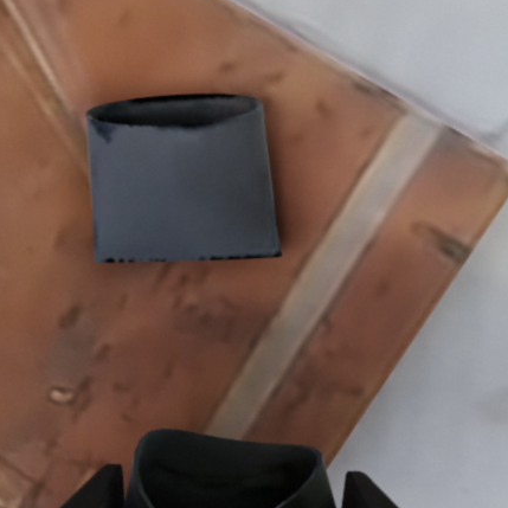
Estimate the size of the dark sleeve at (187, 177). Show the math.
Actual span ≈ 3.7 cm
Endpoints: (89, 183), (270, 173)
Span in the image = √((270 - 89)² + (183 - 173)²) = 181 px
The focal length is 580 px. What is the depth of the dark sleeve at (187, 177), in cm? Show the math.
Distance = focal length · actual span / span in the image = 580 · 3.7 / 181 = 11.9 cm
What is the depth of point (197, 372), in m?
0.141
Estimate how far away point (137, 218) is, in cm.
11.8
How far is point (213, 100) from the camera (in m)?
0.124
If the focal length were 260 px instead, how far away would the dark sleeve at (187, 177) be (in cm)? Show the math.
Distance = focal length · actual span / span in the image = 260 · 3.7 / 181 = 5.3 cm
